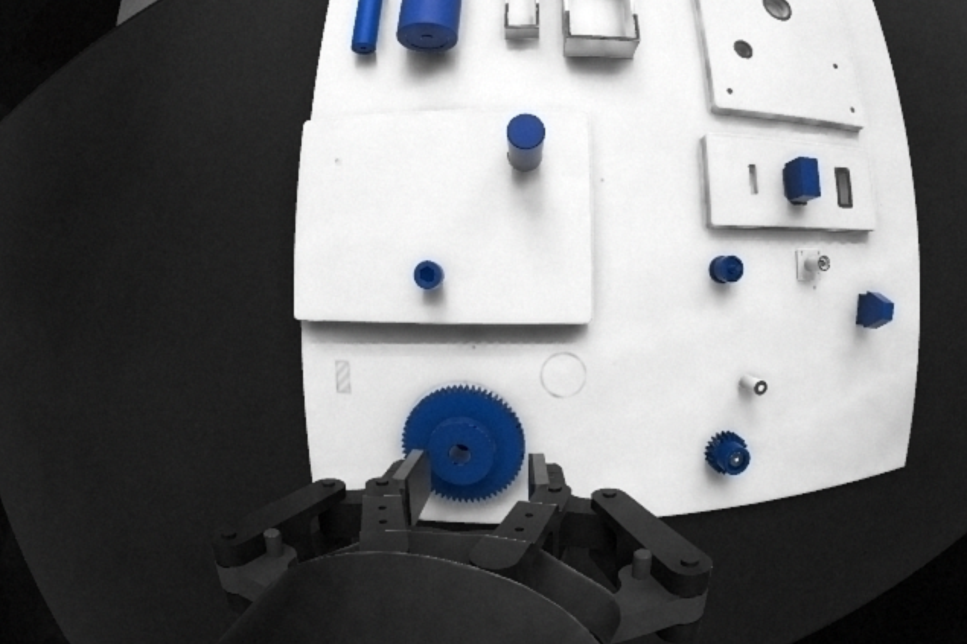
Input: How far apart are the jaw tips and the small blue gear?
Output: roughly 13.2 centimetres
Input: Quick sanity check: is the thin blue cylinder at pixel x=373, y=8 closer than 15 centimetres to the end effector tips? Yes or no?
Output: no
Input: What's the image-vertical offset of point x=842, y=605 from the gripper's line in the wrist camera?
Output: 16.4 centimetres down
Input: fingertips to point x=422, y=130 under 40 centimetres? Yes or no?
Output: yes
Input: Tell me which way, left or right, the TCP should go for point x=250, y=29.
Output: left
Input: Along the approach direction, how far is point x=250, y=29 past the fingertips?
Output: roughly 4.9 centimetres
